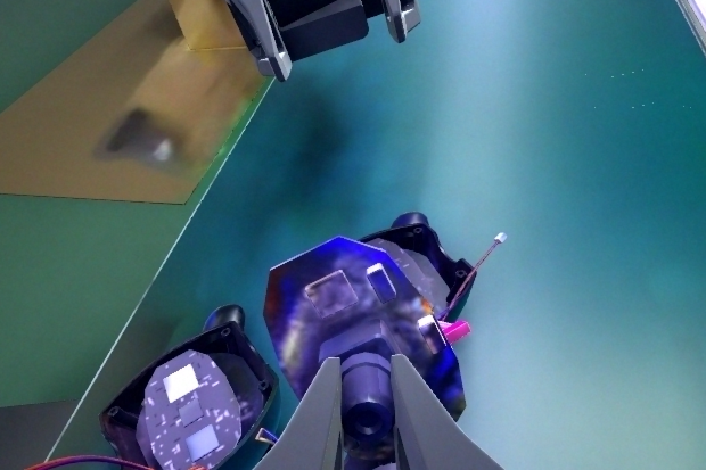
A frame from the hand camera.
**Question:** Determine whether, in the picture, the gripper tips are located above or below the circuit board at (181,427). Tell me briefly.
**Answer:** The gripper tips appear above the circuit board at (181,427) in the picture.

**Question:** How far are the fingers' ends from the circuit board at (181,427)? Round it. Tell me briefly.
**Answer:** Close to 16 cm.

